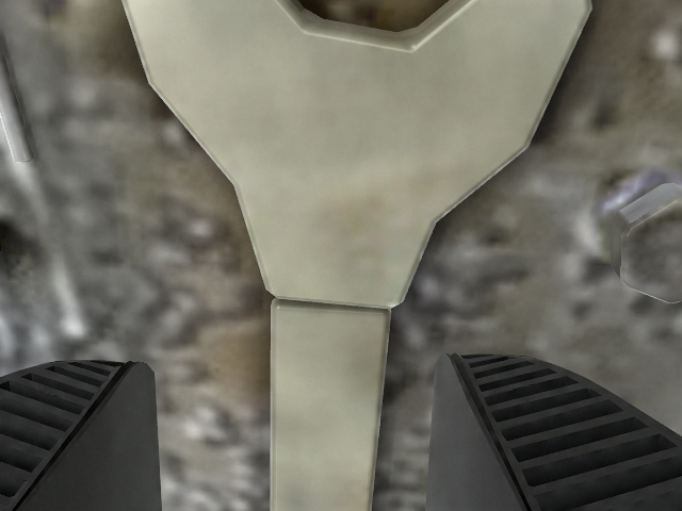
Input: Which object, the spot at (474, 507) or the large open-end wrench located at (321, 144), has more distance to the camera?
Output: I'd go with the large open-end wrench located at (321, 144).
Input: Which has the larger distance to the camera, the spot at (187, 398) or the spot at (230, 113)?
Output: My answer is the spot at (187, 398).
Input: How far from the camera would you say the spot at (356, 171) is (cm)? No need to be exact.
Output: 10 centimetres.
